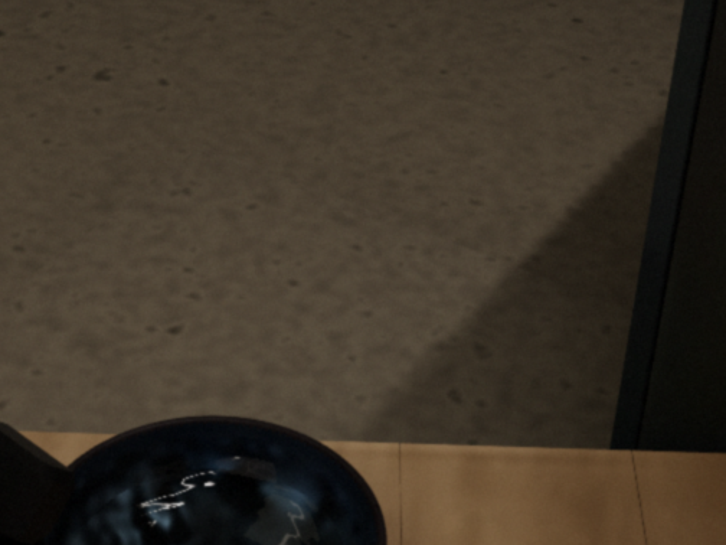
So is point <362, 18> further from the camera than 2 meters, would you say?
yep

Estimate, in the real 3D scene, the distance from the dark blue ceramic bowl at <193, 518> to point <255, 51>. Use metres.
1.43 meters

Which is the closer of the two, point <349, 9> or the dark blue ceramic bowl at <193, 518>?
the dark blue ceramic bowl at <193, 518>

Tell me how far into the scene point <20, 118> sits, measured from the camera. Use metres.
2.30 meters

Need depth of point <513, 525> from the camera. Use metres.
1.12 meters

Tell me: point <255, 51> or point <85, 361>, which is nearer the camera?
point <85, 361>

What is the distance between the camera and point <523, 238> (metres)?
2.13 meters

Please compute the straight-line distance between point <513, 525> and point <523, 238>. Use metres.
1.04 meters

